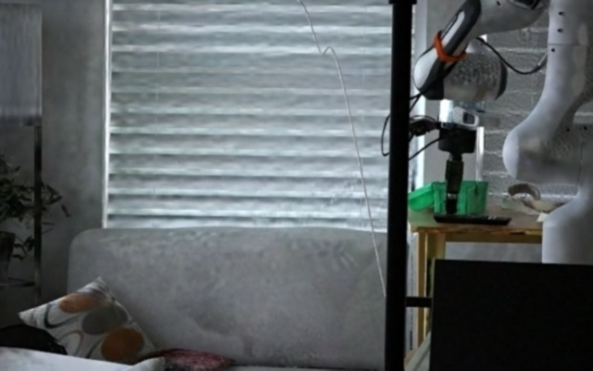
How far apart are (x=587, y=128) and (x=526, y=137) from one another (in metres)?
0.111

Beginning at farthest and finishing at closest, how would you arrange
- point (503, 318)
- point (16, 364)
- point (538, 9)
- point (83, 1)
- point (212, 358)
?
point (83, 1) > point (212, 358) > point (16, 364) > point (538, 9) > point (503, 318)

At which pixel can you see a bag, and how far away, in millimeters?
(533,209), 3913 millimeters

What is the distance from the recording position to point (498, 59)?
3.671 metres

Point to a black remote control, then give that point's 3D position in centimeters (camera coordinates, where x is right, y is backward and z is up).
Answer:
[505, 222], at (40.8, -365.7, -7.1)

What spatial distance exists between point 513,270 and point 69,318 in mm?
2291

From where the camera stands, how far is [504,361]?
2.583 metres

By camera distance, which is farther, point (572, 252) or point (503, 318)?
point (572, 252)

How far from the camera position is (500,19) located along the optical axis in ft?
11.455

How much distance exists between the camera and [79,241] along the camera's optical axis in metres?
5.138

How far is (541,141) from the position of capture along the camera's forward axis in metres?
3.252

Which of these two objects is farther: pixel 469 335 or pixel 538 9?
pixel 538 9

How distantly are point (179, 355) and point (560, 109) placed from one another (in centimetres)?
183.8

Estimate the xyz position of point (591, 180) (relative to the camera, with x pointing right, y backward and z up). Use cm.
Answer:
(51.4, -326.3, 0.9)

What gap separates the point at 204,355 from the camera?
15.990 ft

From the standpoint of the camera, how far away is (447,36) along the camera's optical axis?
3578mm

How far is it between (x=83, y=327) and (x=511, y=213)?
4.258ft

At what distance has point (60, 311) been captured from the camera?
4716mm

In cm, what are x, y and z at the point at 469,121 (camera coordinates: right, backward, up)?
(34.3, -371.6, 12.6)
